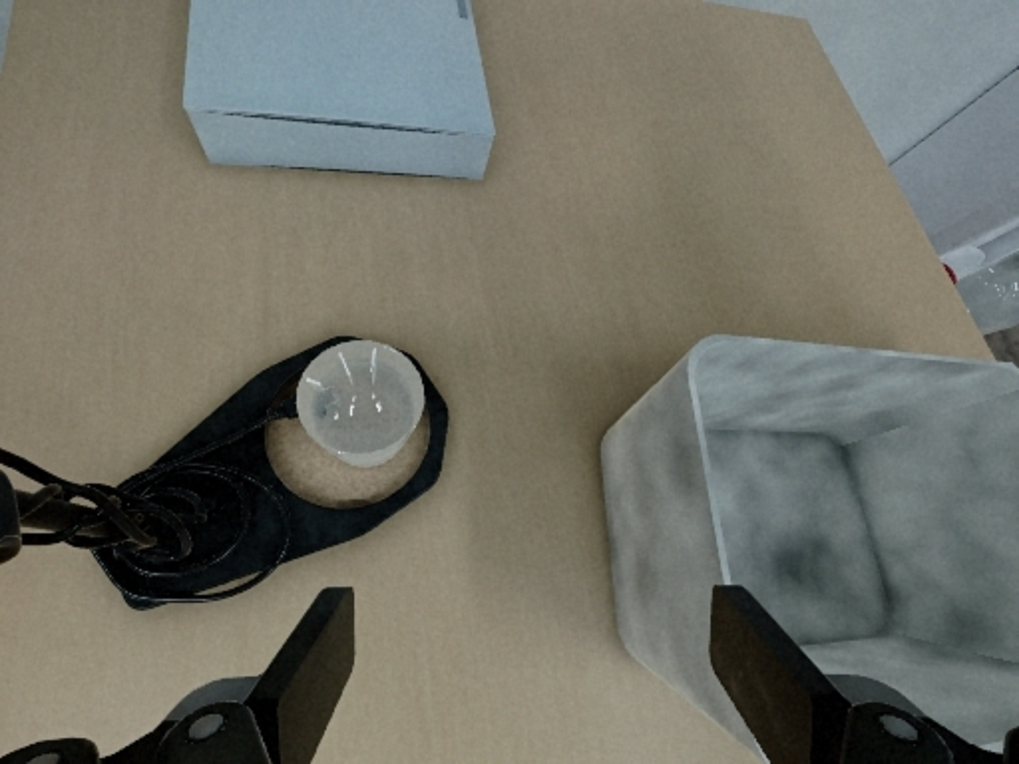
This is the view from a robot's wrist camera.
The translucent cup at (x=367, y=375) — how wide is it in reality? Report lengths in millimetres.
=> around 73 mm
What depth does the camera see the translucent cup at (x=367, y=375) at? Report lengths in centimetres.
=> around 32.5 cm
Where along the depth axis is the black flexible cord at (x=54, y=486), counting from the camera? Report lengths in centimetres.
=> around 16.6 cm
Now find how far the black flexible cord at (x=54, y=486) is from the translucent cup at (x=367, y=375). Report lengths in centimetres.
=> around 17.7 cm
